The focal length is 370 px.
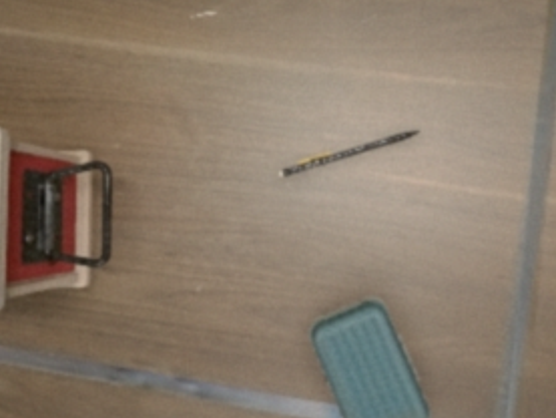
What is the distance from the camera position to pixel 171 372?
40.8 cm

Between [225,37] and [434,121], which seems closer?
[434,121]

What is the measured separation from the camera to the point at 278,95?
39.4 centimetres

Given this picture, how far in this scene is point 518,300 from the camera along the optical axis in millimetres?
341

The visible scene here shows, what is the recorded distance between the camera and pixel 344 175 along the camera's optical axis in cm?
37.8

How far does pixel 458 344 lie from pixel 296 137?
0.874 feet

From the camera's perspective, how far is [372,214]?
37.2cm

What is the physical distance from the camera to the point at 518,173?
344 mm

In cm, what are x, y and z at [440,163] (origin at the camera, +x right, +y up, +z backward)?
(17.0, 4.7, -36.0)

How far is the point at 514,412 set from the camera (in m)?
0.34

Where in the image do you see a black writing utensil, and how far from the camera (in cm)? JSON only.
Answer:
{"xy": [392, 139], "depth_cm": 36.2}

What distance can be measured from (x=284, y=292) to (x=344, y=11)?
0.999ft

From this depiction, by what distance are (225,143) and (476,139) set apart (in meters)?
0.26

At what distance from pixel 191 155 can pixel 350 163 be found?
17.1 centimetres

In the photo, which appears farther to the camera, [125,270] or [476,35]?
[125,270]

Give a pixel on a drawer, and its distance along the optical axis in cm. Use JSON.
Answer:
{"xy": [37, 252], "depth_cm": 37.1}

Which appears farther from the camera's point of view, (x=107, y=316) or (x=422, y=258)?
(x=107, y=316)

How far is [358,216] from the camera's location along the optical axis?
1.228 ft

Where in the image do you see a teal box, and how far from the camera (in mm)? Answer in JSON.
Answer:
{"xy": [368, 348], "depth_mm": 322}

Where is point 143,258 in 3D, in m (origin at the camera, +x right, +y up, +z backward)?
(-0.140, -0.051, -0.418)
